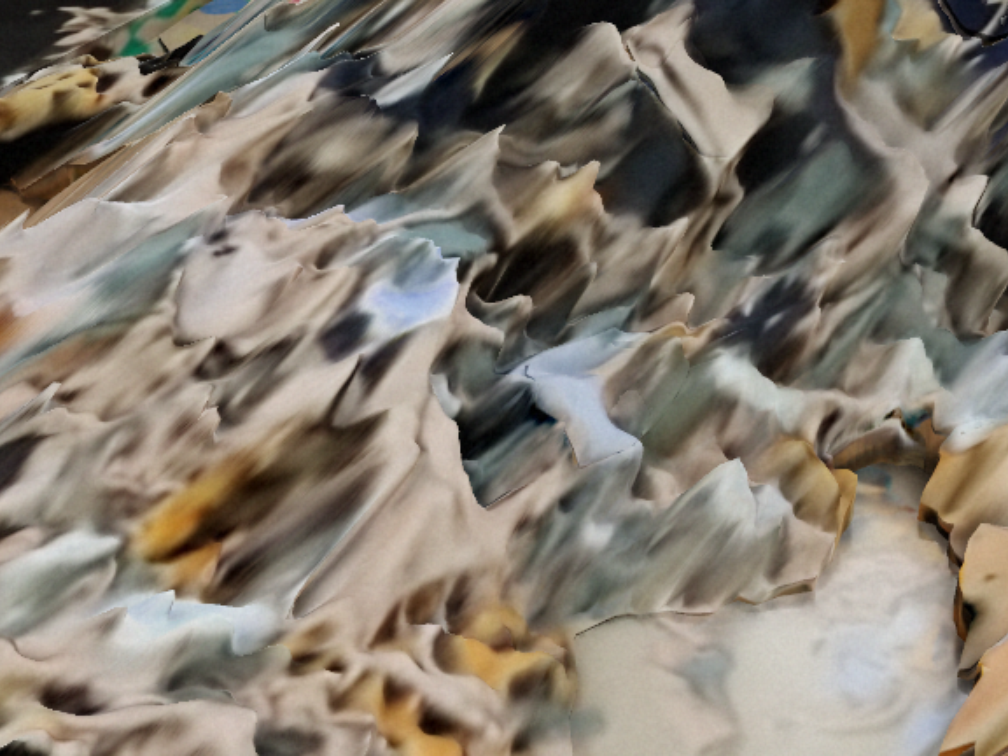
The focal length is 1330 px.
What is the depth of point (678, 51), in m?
0.556
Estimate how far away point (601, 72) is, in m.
0.555
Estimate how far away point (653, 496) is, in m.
0.506
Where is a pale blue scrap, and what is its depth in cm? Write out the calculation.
Pixel: (616, 410)
Opposite edges: (549, 416), (688, 360)
Size in the image = sqrt((688 - 549)^2 + (416 - 360)^2) = 150 px
True size: about 6.1 cm
Distance = focal length * true size / size in the image = 1330 * 6.1 / 150 = 54.1 cm
